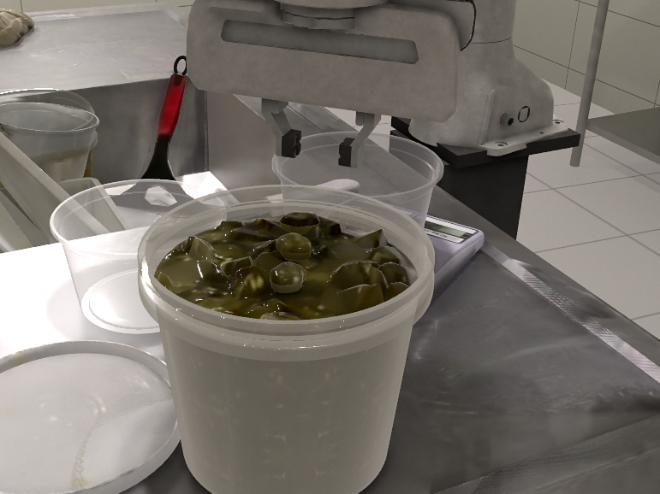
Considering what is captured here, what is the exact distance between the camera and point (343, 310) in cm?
55.8

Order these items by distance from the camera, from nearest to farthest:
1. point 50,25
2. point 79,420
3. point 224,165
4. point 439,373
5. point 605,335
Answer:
point 79,420 < point 439,373 < point 605,335 < point 224,165 < point 50,25

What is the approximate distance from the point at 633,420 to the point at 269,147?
2.395 feet

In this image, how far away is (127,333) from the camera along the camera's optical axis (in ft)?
2.587

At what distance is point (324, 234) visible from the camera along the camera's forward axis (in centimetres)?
65.0

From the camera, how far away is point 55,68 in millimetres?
1484

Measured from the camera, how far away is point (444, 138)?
1.177 metres

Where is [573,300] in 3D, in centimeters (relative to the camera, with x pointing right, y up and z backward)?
(23.2, -5.1, -84.5)

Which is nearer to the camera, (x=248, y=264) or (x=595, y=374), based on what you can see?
(x=248, y=264)

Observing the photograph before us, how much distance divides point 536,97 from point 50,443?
816 millimetres

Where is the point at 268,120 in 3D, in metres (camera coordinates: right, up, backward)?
(-0.046, 0.094, -0.652)

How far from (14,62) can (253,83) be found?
102.3 centimetres

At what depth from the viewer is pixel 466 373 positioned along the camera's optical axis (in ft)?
2.465

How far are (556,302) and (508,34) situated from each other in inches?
17.02

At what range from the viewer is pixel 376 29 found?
23.24 inches

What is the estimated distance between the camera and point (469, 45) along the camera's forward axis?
1125 mm

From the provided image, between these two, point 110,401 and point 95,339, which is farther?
point 95,339
